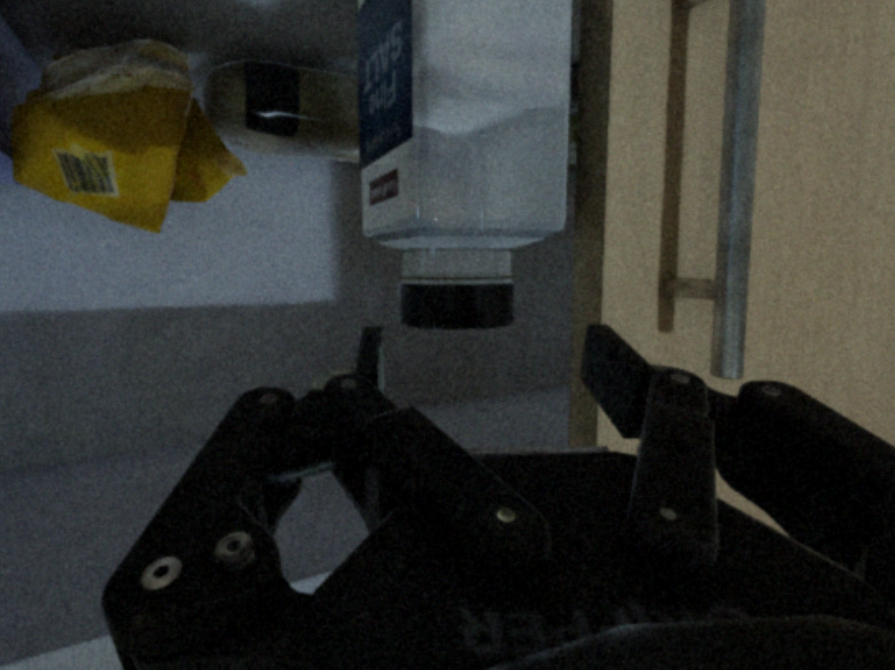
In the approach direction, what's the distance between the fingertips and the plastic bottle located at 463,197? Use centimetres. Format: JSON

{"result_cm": 3.1}

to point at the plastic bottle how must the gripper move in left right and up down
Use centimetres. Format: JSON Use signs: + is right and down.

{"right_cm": -0.4, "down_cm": -4.6}

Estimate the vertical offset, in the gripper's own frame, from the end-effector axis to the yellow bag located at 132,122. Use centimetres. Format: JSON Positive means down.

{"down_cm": -7.3}

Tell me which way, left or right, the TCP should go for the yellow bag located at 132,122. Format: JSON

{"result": "left"}

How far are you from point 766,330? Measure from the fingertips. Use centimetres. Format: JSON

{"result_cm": 19.6}

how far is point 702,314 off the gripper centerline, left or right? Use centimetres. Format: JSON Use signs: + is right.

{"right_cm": 12.3}

